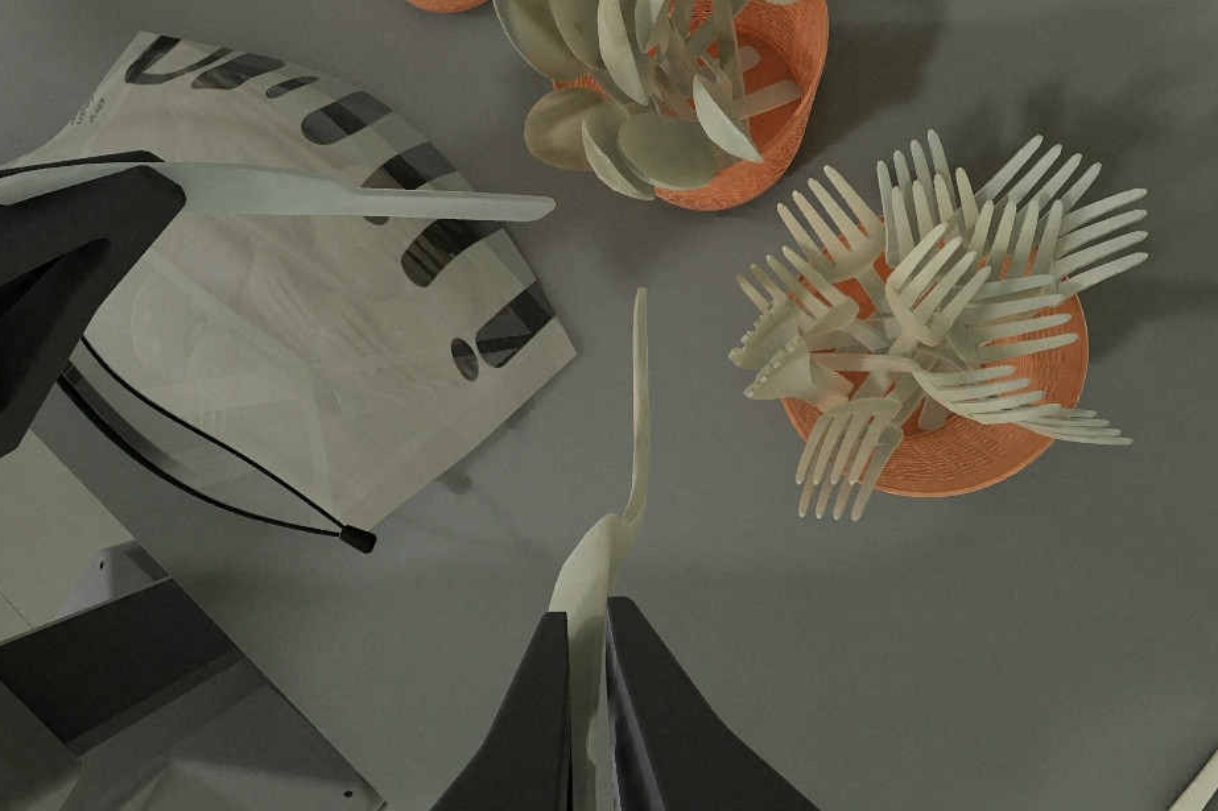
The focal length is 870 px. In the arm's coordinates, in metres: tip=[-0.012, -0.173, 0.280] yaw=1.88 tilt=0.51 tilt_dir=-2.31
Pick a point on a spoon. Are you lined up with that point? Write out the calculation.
Spoon: pixel (655, 161)
Where the gripper would land: (733, 421)
Gap right in the image ≈ -0.017 m
Gap up in the image ≈ 0.099 m
Image right, in the arm's axes = (cos(yaw), sin(yaw)) = (cos(1.88), sin(1.88)) = (-0.304, 0.953)
Image up, in the arm's axes = (-sin(yaw), cos(yaw)) = (-0.953, -0.304)
Move = gap right × image right + gap up × image up = -0.017 × (-0.304, 0.953) + 0.099 × (-0.953, -0.304) = (-0.089, -0.046) m
Goal = tip + move = (-0.012, -0.173) + (-0.089, -0.046) = (-0.101, -0.219) m
Length of the move = √((-0.089)² + (-0.046)²) = 0.100 m
Lined up (within 0.02 m)? 0.100 ≥ 0.02, so no
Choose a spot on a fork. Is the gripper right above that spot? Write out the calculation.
Fork: pixel (839, 363)
Where the gripper would land: (733, 421)
Gap right in the image ≈ 0.044 m
Gap up in the image ≈ 0.028 m
Image right, in the arm's axes = (cos(yaw), sin(yaw)) = (cos(1.88), sin(1.88)) = (-0.304, 0.953)
Image up, in the arm's axes = (-sin(yaw), cos(yaw)) = (-0.953, -0.304)
Move = gap right × image right + gap up × image up = 0.044 × (-0.304, 0.953) + 0.028 × (-0.953, -0.304) = (-0.040, 0.033) m
Goal = tip + move = (-0.012, -0.173) + (-0.040, 0.033) = (-0.052, -0.140) m
Length of the move = √((-0.040)² + 0.033²) = 0.052 m
Lined up (within 0.02 m)? 0.052 ≥ 0.02, so no
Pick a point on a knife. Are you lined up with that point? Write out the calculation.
Knife: pixel (284, 183)
Where the gripper would land: (733, 421)
Gap right in the image ≈ -0.075 m
Gap up in the image ≈ 0.074 m
Image right, in the arm's axes = (cos(yaw), sin(yaw)) = (cos(1.88), sin(1.88)) = (-0.304, 0.953)
Image up, in the arm's axes = (-sin(yaw), cos(yaw)) = (-0.953, -0.304)
Move = gap right × image right + gap up × image up = -0.075 × (-0.304, 0.953) + 0.074 × (-0.953, -0.304) = (-0.048, -0.094) m
Goal = tip + move = (-0.012, -0.173) + (-0.048, -0.094) = (-0.060, -0.267) m
Length of the move = √((-0.048)² + (-0.094)²) = 0.106 m
Lined up (within 0.02 m)? 0.106 ≥ 0.02, so no
